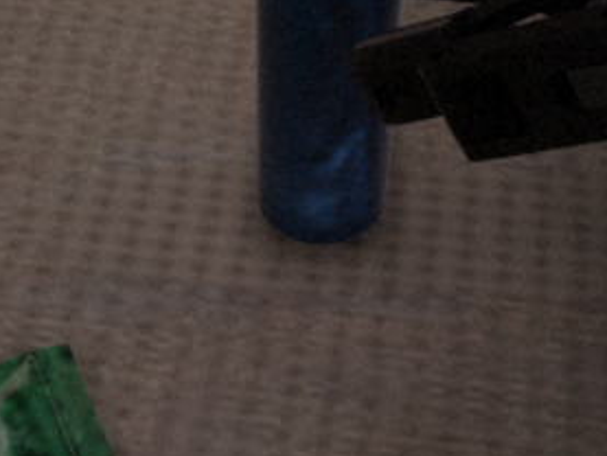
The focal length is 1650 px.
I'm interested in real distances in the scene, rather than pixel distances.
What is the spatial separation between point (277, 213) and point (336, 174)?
2.9 cm

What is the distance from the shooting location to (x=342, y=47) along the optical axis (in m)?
0.45

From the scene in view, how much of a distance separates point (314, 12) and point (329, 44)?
1.2 cm

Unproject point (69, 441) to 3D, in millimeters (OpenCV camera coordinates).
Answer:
(-65, 59, 453)

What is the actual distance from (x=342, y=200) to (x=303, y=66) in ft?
0.18

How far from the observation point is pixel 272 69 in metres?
0.47

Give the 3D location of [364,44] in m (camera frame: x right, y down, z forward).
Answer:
(0.015, -0.044, 0.400)

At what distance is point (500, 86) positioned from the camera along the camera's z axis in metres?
0.36

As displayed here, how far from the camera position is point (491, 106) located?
0.36 m

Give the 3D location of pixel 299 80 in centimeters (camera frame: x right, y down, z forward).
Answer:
(-0.1, -4.1, 46.1)

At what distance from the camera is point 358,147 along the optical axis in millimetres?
481

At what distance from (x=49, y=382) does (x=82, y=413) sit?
15 millimetres

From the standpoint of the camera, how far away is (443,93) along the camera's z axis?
1.159ft

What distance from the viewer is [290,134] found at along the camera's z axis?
18.81 inches

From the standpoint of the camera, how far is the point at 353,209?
0.50m

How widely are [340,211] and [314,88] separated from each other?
1.97 inches

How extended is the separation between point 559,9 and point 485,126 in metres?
0.03

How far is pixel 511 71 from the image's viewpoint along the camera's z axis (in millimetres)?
336
